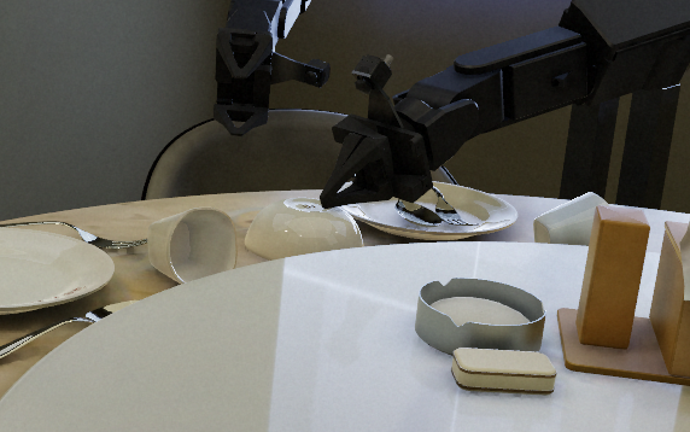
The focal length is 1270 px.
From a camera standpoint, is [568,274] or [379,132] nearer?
[568,274]

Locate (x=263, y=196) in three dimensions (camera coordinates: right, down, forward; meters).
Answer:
(-0.091, -0.022, 1.425)

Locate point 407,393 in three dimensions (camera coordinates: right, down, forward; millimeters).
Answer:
(43, 124, 886)

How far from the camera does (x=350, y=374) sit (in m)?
0.907

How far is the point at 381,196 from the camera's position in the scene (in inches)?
49.84

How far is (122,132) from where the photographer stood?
2933mm

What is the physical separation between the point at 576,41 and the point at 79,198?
1.702 meters

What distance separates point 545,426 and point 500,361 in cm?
6.8

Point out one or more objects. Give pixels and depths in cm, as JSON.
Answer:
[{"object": "upright brown block", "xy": [614, 298], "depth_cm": 97.2}, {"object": "white plate", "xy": [51, 258], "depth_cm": 112.6}, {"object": "silver spoon", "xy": [10, 346], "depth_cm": 93.8}, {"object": "white cup", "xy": [186, 238], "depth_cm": 117.2}, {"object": "silver fork", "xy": [93, 241], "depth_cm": 120.5}, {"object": "small cream box", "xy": [474, 361], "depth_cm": 90.5}]

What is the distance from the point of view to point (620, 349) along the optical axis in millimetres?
987

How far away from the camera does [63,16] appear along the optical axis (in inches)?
105.14

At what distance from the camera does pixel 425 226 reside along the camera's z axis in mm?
1319

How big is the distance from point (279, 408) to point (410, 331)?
0.605 ft

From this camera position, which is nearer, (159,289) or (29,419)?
(29,419)

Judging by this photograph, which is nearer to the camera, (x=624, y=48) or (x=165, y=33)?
(x=624, y=48)

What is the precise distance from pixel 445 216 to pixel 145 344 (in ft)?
1.711

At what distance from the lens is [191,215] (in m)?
1.131

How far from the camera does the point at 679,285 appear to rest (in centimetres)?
94.6
